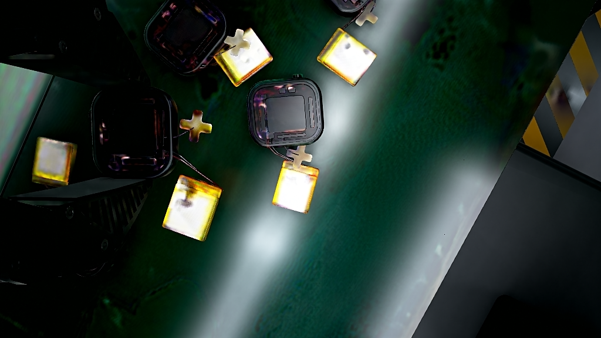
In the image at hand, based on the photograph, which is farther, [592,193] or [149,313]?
[592,193]

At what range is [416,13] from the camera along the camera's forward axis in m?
0.236

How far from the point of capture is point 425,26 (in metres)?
0.236

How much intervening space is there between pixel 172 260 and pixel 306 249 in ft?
0.291

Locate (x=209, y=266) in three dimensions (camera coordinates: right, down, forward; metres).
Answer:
(-0.060, 0.064, 0.250)

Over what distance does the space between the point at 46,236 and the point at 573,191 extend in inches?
25.61

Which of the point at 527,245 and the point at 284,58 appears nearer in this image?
the point at 284,58

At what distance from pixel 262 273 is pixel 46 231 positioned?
0.151 meters

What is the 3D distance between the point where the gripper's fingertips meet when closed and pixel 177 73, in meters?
0.062

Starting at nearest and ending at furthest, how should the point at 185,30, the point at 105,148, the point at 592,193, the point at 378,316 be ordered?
the point at 105,148 < the point at 185,30 < the point at 378,316 < the point at 592,193

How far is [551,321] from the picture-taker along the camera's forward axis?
521 millimetres

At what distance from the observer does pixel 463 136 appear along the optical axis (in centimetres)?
24.1

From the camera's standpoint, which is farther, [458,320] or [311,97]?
[458,320]

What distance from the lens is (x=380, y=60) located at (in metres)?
0.238

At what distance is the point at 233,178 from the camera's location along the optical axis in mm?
245

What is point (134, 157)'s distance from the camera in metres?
0.193

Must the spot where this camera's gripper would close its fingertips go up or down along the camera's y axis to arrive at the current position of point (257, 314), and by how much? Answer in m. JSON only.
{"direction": "down", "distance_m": 0.116}

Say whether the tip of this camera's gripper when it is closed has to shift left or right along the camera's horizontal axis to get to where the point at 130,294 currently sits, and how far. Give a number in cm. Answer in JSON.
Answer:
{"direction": "left", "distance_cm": 2.3}

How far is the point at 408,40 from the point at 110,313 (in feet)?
0.865

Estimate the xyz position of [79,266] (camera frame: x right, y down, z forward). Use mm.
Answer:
(-79, 35, 135)

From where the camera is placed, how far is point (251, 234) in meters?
0.248

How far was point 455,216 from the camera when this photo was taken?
0.245 m

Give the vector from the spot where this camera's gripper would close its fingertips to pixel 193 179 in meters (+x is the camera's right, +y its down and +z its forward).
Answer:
(0.035, 0.024, -0.002)

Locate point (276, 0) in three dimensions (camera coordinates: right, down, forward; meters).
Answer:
(-0.015, -0.105, 0.236)

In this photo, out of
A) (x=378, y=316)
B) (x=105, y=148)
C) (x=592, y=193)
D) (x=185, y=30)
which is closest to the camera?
(x=105, y=148)

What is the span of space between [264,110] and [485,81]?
0.140 meters

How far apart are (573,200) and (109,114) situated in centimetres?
62.2
